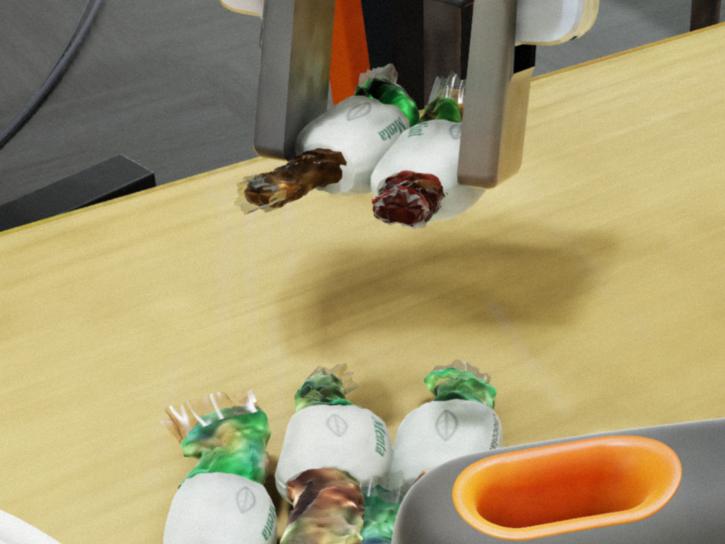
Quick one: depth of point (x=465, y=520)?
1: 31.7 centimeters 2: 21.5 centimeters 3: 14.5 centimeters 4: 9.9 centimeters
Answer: 2
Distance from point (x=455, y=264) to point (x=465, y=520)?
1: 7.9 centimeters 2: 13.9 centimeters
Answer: 2
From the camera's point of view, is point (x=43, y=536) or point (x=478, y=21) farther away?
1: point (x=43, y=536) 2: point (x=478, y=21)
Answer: 2
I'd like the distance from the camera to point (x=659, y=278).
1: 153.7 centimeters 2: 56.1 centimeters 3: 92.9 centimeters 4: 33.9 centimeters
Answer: 4
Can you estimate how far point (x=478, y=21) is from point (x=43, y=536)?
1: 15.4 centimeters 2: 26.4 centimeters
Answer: 1
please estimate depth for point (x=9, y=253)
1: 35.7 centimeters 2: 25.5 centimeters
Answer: 1
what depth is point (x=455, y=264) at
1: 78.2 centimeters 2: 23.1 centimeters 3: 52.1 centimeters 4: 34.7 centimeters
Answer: 4
